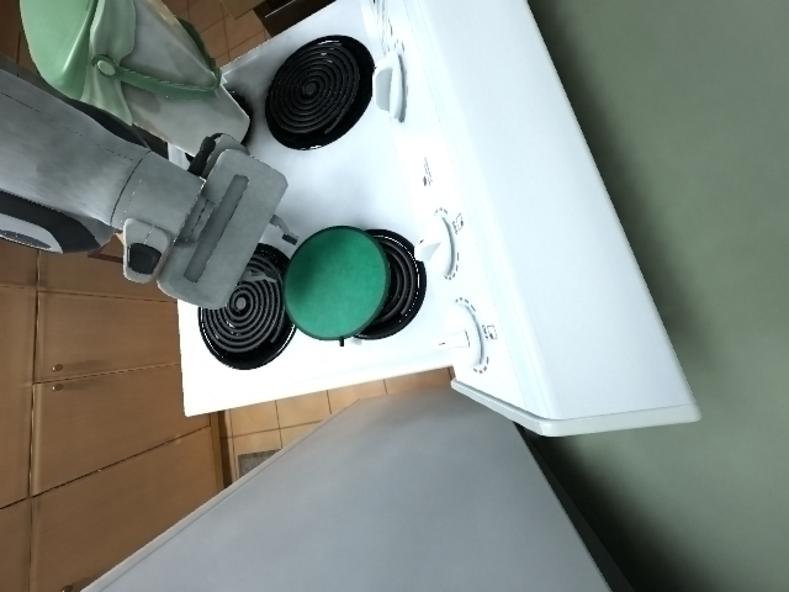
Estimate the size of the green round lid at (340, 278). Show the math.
Real size ≈ 19.7 cm
Edge pixels: (294, 325), (378, 241)
Apparent size = sqrt((378 - 294)^2 + (325 - 241)^2) = 119 px
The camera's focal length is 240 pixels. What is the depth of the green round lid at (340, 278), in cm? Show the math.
Distance from the camera = focal length * real size / apparent size = 240 * 19.7 / 119 = 39.7 cm
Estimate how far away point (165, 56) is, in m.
0.35
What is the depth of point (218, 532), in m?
0.44
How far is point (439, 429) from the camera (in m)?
0.67
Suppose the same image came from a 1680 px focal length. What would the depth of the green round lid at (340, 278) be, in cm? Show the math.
Distance from the camera = focal length * real size / apparent size = 1680 * 19.7 / 119 = 278.1 cm
